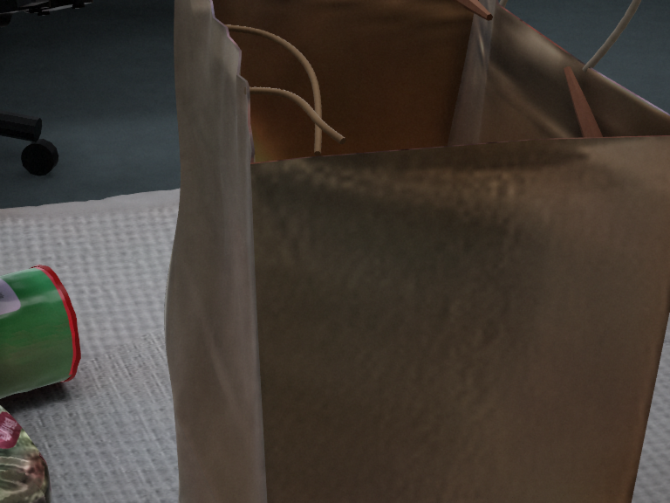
the spot at column 529, row 328 distance from viewpoint: 0.790 m
the spot at column 664, row 114 range from camera: 0.795 m
foreground pick, the spot at column 539, row 95 vs the spot at column 119, row 263: The spot at column 539, row 95
3D dist the spot at column 235, row 127 to the spot at column 529, row 328: 0.152 m
the spot at column 659, row 458 or the spot at column 235, row 127 farther away: The spot at column 659, row 458
d(the spot at column 119, row 263, the spot at column 539, row 95): 0.563 m
